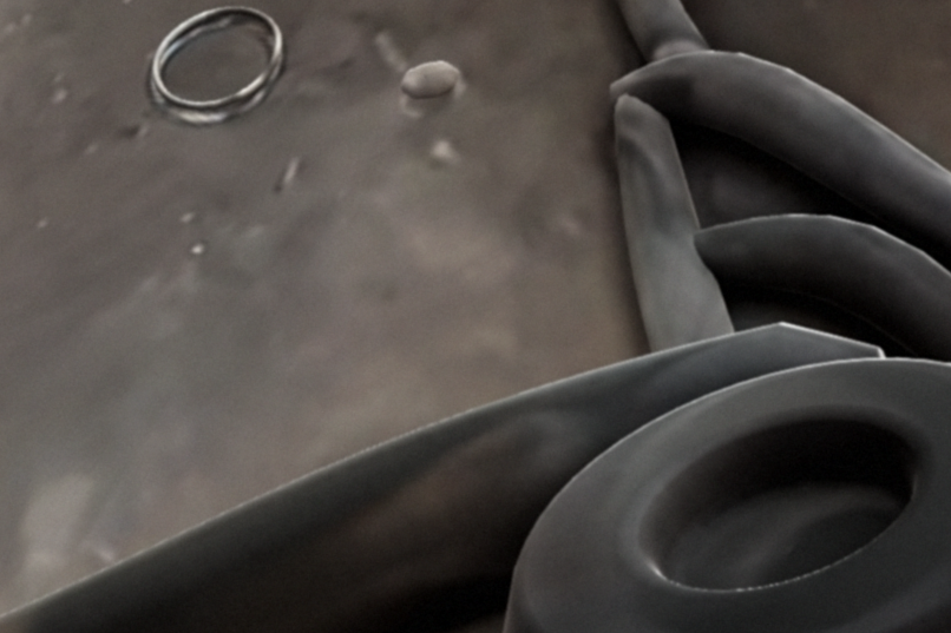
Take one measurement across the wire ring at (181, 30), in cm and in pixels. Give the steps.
True size ~ 4.0 cm
Edges: (154, 83), (280, 33)
Size in the image = sqrt((280 - 154)**2 + (83 - 33)**2) = 136 px
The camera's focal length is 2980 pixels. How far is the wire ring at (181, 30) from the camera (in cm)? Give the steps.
Distance = focal length * true size / size in the image = 2980 * 4.0 / 136 = 87.6 cm
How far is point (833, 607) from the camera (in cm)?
54.5
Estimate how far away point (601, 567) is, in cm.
58.1
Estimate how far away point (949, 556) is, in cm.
54.9
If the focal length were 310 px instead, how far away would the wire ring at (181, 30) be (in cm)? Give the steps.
Distance = focal length * true size / size in the image = 310 * 4.0 / 136 = 9.1 cm
